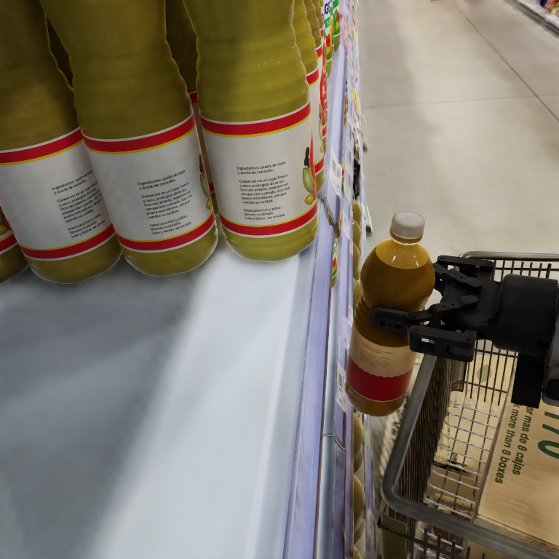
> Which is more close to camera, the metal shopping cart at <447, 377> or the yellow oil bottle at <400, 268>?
yellow oil bottle
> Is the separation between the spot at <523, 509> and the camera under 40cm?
no
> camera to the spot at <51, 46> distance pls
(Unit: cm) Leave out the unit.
38.6
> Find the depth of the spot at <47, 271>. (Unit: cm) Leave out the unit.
39.8
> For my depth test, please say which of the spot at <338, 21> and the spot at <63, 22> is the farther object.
spot at <338, 21>
